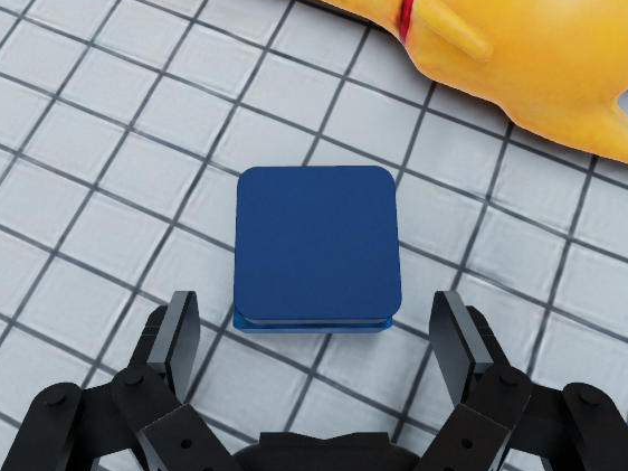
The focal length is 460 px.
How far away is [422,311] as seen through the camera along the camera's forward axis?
225mm

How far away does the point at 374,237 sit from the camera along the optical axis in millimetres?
181

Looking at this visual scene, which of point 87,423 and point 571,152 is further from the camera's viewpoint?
point 571,152

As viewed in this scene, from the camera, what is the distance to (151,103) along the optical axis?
0.831 feet

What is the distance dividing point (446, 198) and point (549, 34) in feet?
0.275

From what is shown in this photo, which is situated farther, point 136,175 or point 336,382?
point 136,175

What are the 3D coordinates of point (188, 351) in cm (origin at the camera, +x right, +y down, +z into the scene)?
(-4.2, 3.8, 15.1)

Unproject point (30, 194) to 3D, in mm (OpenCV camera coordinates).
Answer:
(-149, -22, 237)

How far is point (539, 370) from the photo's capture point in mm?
219

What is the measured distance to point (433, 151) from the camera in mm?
249

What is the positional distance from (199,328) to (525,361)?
0.153m

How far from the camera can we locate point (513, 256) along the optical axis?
0.234m

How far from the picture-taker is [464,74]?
0.225m

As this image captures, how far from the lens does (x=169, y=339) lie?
13.7 centimetres

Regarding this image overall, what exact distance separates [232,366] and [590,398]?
14.7cm

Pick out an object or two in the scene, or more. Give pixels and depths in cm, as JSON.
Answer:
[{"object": "blue square block", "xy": [293, 220], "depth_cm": 18.2}]

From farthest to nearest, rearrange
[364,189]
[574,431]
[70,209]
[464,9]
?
[70,209], [464,9], [364,189], [574,431]

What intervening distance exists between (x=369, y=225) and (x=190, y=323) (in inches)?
3.04
